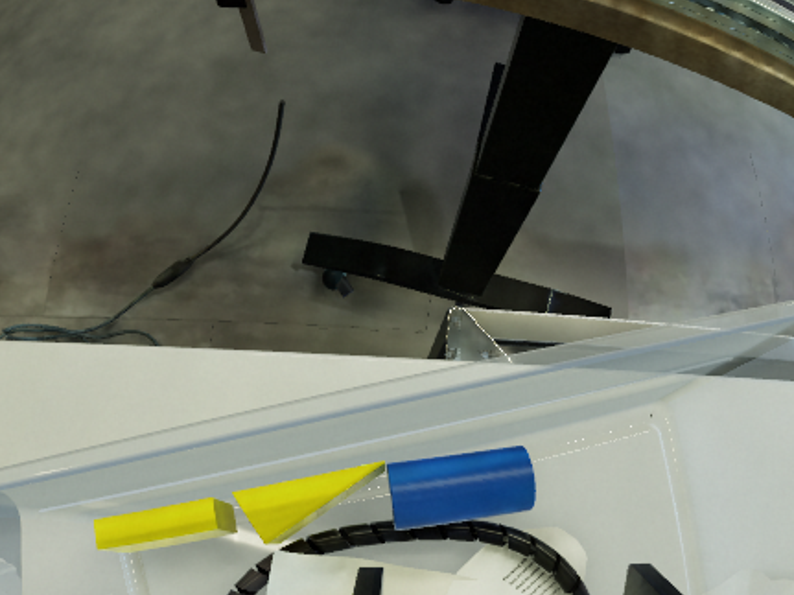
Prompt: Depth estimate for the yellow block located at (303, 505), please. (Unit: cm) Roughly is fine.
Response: 21 centimeters.

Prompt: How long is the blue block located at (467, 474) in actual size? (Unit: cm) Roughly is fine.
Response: 6 centimeters.

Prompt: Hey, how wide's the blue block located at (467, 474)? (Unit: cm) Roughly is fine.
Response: 3 centimeters.

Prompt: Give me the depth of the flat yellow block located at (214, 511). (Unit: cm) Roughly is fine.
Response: 21 centimeters.

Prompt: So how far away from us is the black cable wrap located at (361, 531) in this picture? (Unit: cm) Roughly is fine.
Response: 23 centimeters.

